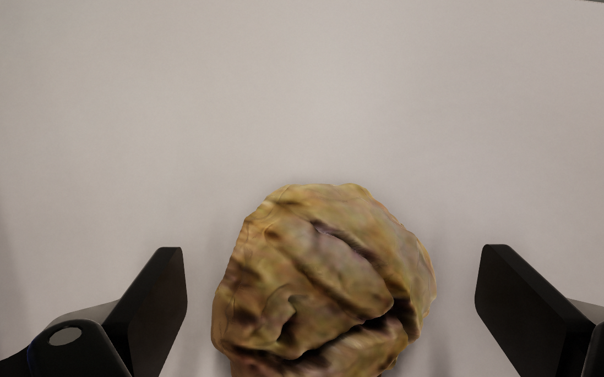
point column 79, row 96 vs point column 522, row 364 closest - point column 522, row 364
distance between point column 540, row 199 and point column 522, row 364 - 10.6 cm
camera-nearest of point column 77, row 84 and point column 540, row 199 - point column 540, row 199
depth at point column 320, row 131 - 19.3 cm
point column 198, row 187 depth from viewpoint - 18.0 cm
